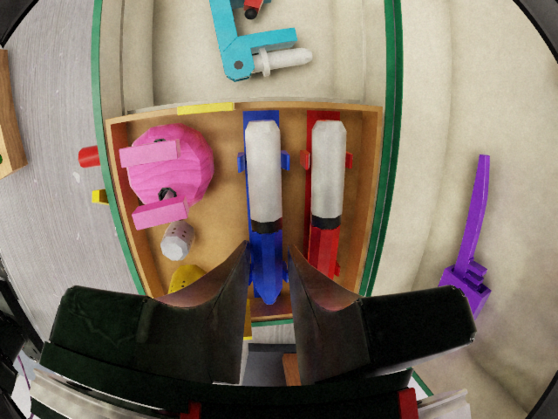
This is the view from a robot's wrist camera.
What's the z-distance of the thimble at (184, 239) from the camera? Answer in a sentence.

Seen from the camera, the thimble at (184, 239) lies at a depth of 129 millimetres.

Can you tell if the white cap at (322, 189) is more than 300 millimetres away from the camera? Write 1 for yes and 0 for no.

0

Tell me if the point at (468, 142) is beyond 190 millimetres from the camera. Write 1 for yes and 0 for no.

0

